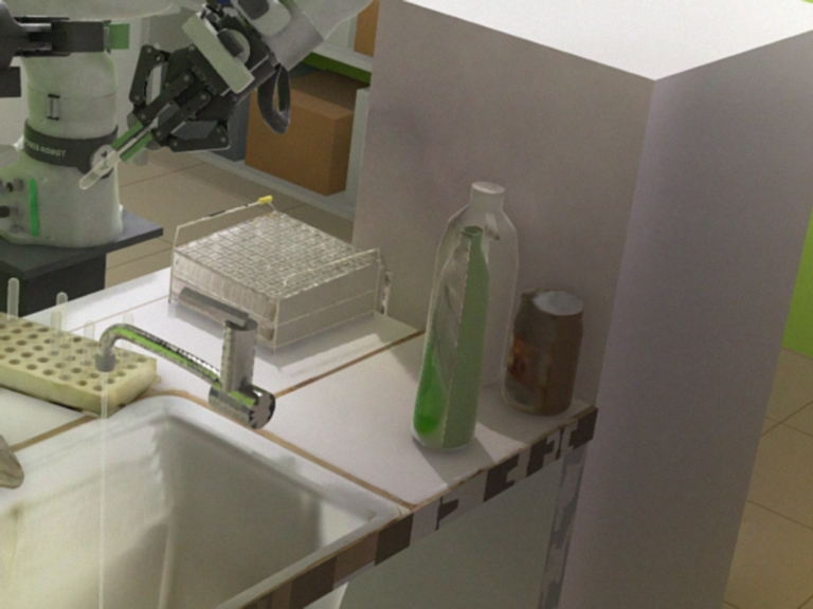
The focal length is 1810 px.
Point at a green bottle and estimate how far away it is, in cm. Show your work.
Location: (458, 300)
Edge pixels: (440, 450), (468, 251)
Size in pixels = sqrt((468 - 440)**2 + (450 - 251)**2) = 201 px
Actual size ~ 22.0 cm
Distance = focal length * actual size / size in pixels = 1810 * 22.0 / 201 = 198.1 cm
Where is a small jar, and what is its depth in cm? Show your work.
Location: (541, 383)
Edge pixels: (506, 363), (576, 374)
Size in pixels = sqrt((576 - 506)**2 + (374 - 363)**2) = 71 px
Actual size ~ 8.0 cm
Distance = focal length * actual size / size in pixels = 1810 * 8.0 / 71 = 203.9 cm
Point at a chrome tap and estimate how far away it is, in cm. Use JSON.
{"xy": [236, 393], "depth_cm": 152.9}
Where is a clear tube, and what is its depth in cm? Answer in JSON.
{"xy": [104, 165], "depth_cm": 179.2}
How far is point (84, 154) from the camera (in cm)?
226.4
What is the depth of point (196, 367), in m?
1.559
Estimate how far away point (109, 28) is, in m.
1.613
